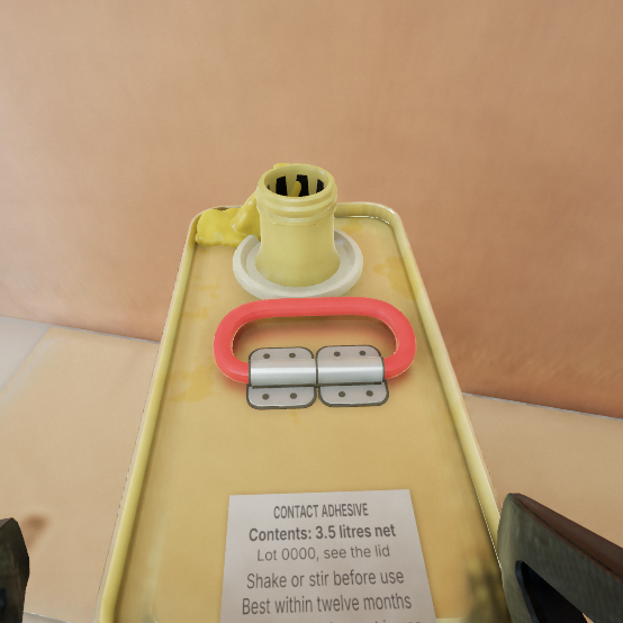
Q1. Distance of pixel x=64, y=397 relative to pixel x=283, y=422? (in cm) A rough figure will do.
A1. 38 cm

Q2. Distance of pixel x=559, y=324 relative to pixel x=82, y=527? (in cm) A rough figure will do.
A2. 40 cm

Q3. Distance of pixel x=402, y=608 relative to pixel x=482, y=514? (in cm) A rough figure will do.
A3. 3 cm

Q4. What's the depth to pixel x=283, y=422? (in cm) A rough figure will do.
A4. 13 cm

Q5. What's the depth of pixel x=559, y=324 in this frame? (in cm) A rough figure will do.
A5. 37 cm

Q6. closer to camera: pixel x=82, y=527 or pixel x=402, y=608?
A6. Pixel x=402, y=608

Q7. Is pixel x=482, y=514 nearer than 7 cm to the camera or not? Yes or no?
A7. No

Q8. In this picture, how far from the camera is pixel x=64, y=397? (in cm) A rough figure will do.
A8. 43 cm

